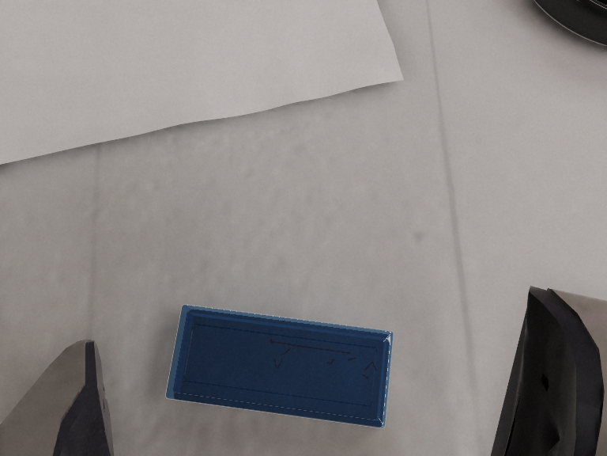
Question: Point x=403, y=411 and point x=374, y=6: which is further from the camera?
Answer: point x=374, y=6

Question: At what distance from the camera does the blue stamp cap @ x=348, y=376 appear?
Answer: 0.136 m

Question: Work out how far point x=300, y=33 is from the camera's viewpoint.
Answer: 0.169 m

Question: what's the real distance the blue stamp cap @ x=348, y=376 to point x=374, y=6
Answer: 0.100 m

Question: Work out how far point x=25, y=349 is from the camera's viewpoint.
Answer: 0.149 m

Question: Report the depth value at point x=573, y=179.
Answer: 0.158 m

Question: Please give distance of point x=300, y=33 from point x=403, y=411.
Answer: 0.101 m

